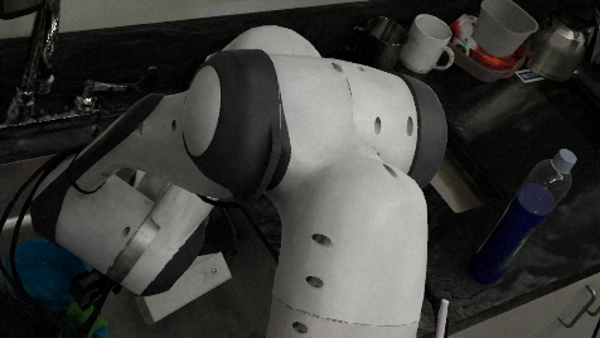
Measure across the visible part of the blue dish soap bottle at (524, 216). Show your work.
Real span ≈ 5.4 cm
Opposite edges: (508, 205), (538, 226)
Span in pixels = √((538 − 508)² + (226 − 205)²) = 37 px
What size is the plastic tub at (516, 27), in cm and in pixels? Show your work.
Real span ≈ 10.7 cm
Opposite edges: (481, 10), (520, 44)
Span in pixels = √((520 − 481)² + (44 − 10)²) = 52 px
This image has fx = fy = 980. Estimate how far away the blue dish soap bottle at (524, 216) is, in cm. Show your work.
Depth = focal length × real span ÷ span in pixels = 980 × 5.4 ÷ 37 = 143.0 cm
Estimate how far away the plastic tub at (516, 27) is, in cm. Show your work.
Depth = focal length × real span ÷ span in pixels = 980 × 10.7 ÷ 52 = 201.7 cm
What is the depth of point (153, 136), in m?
0.914
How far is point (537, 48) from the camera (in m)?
2.057
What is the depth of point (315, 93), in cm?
72.4
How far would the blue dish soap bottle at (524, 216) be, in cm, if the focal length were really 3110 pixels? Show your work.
Depth = focal length × real span ÷ span in pixels = 3110 × 5.4 ÷ 37 = 453.9 cm
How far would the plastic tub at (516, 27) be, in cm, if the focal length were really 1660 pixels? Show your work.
Depth = focal length × real span ÷ span in pixels = 1660 × 10.7 ÷ 52 = 341.6 cm
